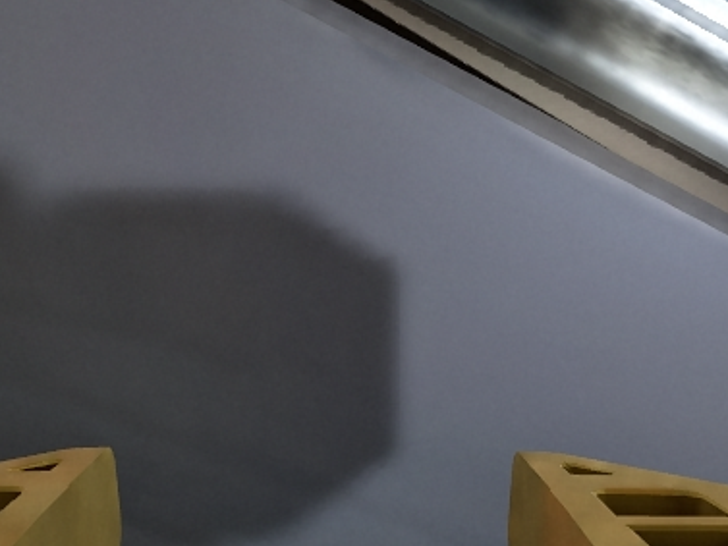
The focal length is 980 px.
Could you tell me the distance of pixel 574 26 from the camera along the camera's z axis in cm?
16.4

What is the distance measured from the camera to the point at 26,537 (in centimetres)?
8.3

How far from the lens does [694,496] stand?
9.9 centimetres

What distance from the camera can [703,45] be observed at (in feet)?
0.551

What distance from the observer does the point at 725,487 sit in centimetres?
10.2

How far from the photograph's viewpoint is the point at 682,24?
0.167 m

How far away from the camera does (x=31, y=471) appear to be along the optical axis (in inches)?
4.12
